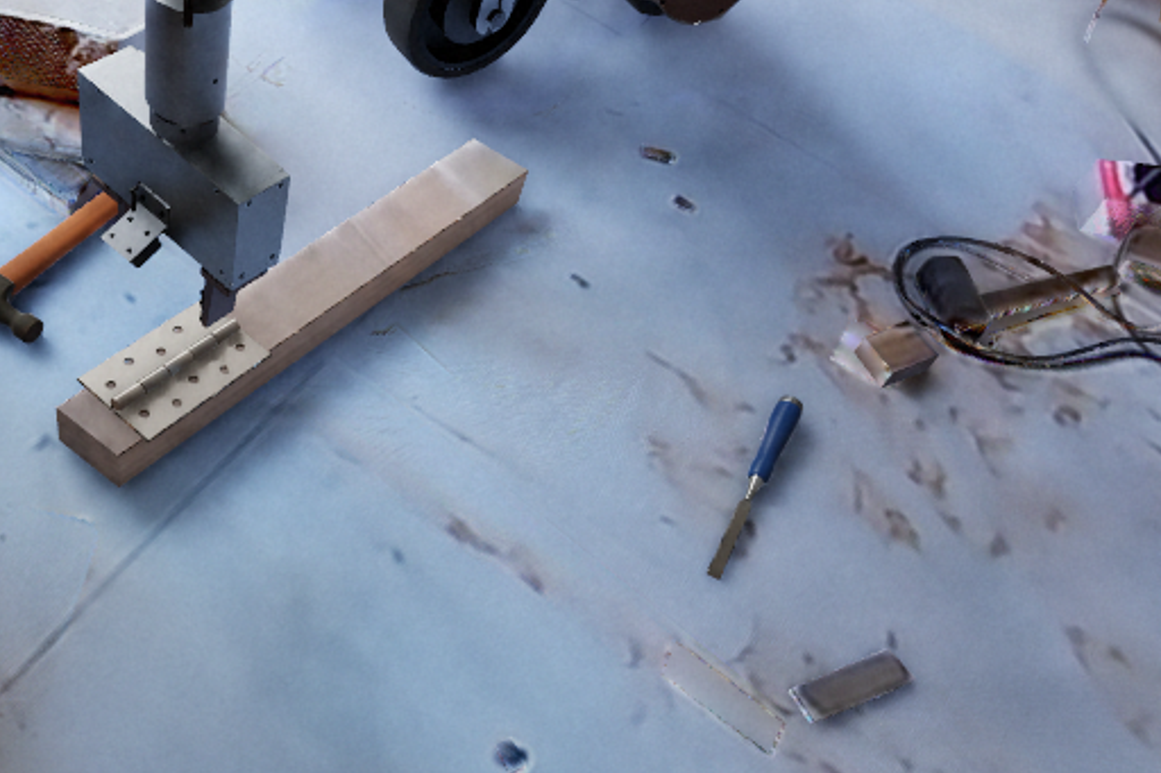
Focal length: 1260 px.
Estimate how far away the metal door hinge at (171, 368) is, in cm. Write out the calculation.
True span: about 12.2 cm
Edges: (115, 409), (237, 322)
Span in the image = sqrt((237 - 115)^2 + (409 - 322)^2) = 150 px
Depth = focal length * true span / span in the image = 1260 * 12.2 / 150 = 102.5 cm
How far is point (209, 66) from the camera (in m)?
0.741
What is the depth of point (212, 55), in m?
0.735
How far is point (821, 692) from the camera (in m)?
1.040
